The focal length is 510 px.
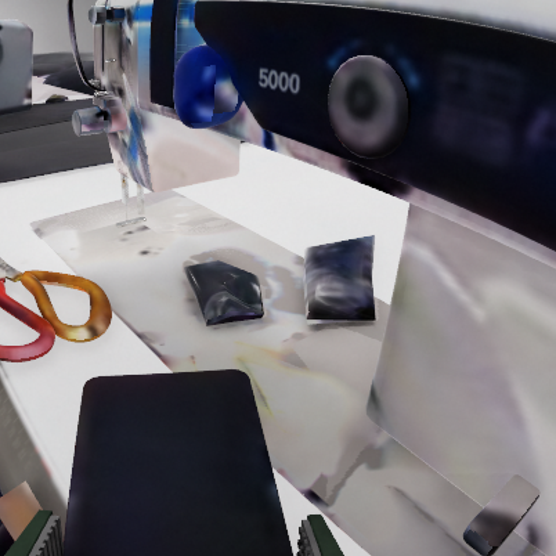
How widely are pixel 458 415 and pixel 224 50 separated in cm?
21.6

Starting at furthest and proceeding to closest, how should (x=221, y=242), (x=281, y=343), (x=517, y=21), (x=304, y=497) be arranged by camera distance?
(x=221, y=242)
(x=281, y=343)
(x=304, y=497)
(x=517, y=21)

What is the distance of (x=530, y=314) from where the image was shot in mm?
187

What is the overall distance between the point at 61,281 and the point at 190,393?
20.8cm

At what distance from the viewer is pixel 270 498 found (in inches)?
6.71

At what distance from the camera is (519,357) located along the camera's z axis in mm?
195

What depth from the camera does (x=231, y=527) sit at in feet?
0.52

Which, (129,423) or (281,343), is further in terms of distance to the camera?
(281,343)

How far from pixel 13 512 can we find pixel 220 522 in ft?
0.36

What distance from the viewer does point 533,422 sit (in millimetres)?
195

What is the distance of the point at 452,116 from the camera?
0.16 metres

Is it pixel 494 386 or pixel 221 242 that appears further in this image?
pixel 221 242

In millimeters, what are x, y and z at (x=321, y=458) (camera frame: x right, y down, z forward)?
(24, 93, 252)

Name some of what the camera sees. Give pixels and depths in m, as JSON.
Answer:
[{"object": "dark grey fabric panel", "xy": [11, 166], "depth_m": 0.637}]

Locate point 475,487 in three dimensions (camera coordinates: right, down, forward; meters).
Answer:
(0.102, 0.103, 0.227)

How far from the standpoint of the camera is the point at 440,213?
0.19 m

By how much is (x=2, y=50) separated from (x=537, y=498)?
1.11m

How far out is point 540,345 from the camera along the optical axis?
0.19 meters
